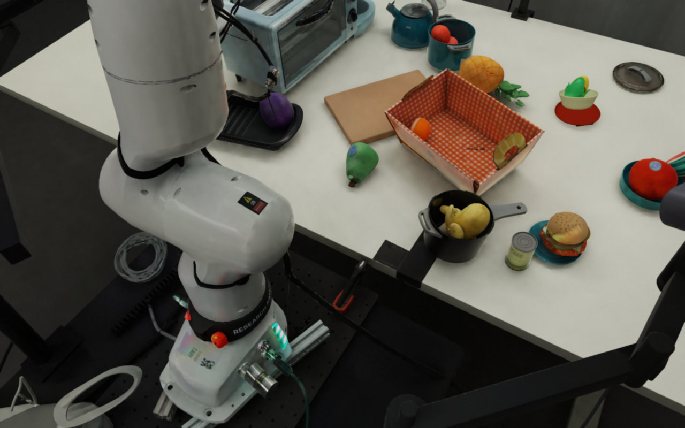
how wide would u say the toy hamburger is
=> Approx. 0.08 meters
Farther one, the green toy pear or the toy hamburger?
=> The green toy pear
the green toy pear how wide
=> Approx. 0.07 meters
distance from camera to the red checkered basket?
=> Approx. 1.14 meters
